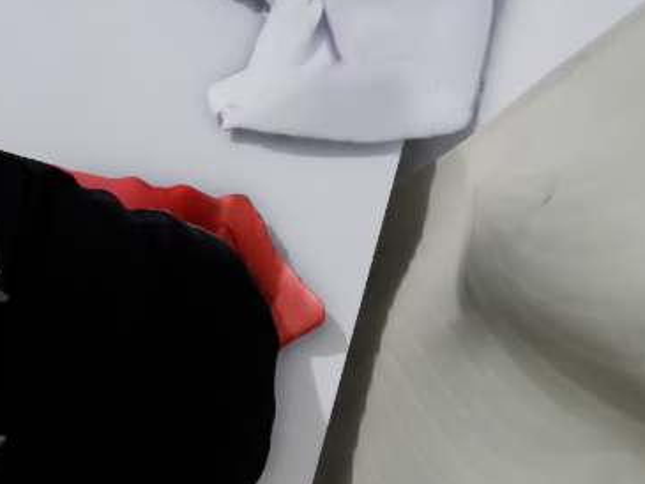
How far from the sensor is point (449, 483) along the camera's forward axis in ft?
0.768

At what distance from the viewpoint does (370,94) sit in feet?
1.042

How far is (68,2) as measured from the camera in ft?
0.953

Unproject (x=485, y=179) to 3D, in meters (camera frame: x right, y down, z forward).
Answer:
(0.065, -0.024, 0.289)

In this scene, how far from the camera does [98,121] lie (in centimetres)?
28.4

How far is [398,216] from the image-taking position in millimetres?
376

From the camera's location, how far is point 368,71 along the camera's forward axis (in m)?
0.318

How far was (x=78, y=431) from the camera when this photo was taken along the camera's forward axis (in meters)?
0.193

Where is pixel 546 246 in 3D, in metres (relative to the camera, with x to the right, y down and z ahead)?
(0.067, 0.003, 0.212)

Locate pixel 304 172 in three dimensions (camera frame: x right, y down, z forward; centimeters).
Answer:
(-1.1, -3.1, 30.9)

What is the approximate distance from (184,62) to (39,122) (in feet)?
0.236

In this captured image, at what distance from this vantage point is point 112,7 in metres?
0.296

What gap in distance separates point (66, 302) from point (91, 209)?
0.127ft

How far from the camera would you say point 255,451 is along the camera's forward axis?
25.7 cm

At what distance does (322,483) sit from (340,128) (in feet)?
0.603
